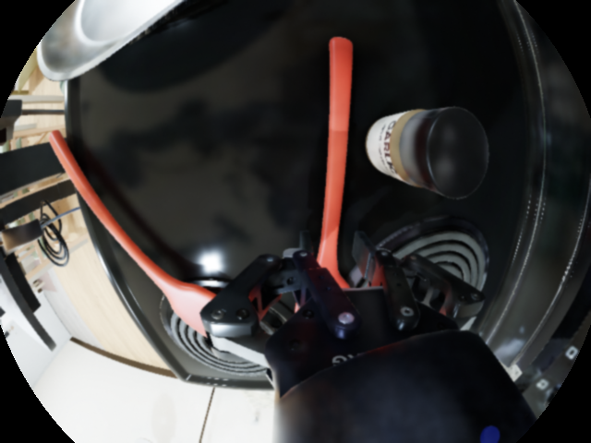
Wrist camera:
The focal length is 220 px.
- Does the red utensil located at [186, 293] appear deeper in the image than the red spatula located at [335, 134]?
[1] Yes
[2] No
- [1] Yes
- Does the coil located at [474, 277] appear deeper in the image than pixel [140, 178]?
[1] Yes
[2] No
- [1] Yes
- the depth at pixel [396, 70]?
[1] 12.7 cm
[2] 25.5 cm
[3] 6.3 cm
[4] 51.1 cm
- [1] 12.7 cm
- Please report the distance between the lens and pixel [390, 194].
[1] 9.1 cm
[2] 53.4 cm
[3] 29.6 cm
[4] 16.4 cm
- [4] 16.4 cm
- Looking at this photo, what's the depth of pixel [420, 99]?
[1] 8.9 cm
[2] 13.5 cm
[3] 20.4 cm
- [2] 13.5 cm
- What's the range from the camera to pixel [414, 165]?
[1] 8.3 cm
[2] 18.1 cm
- [1] 8.3 cm
